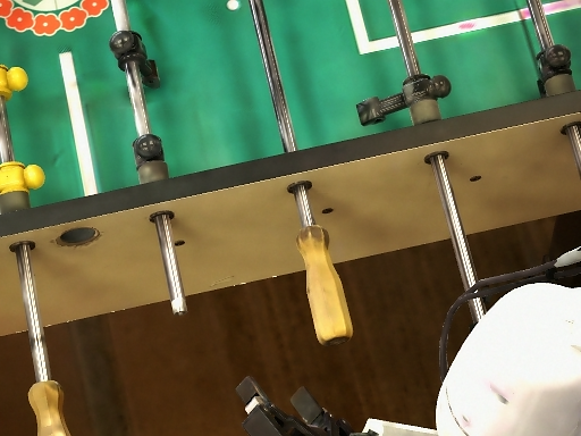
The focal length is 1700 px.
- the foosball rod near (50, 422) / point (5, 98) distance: 1.2 feet
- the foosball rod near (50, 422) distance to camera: 5.6 feet
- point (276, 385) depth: 8.4 feet
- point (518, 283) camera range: 4.3 feet
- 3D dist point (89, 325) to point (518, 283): 4.6 feet
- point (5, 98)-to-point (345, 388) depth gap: 2.3 feet
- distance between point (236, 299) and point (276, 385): 0.5 feet
